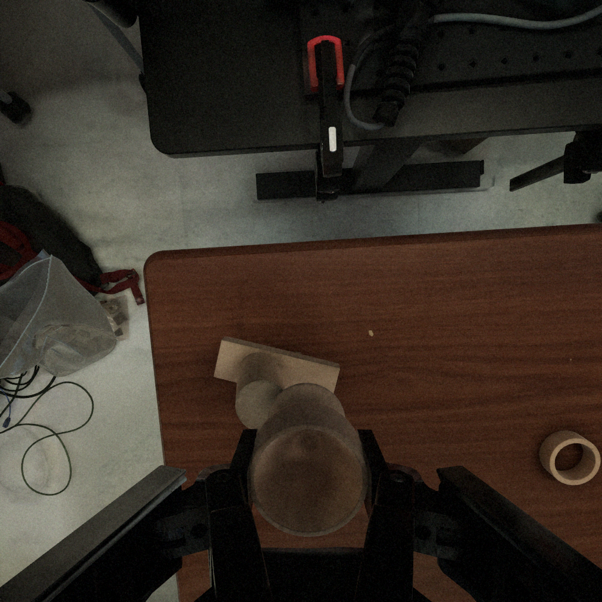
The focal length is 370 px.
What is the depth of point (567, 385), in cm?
30.9
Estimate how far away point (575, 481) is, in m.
0.302
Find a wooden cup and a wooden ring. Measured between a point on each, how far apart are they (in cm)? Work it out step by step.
Wooden cup: at (322, 446), depth: about 16.9 cm
Wooden ring: at (588, 461), depth: about 30.6 cm
Gap across the image: about 24.0 cm
Depth gap = 30.6 - 16.9 = 13.7 cm
Straight-line distance = sqrt(gap across the image^2 + depth gap^2) = sqrt(24.0^2 + 13.7^2) = 27.6 cm
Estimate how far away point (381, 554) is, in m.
0.087
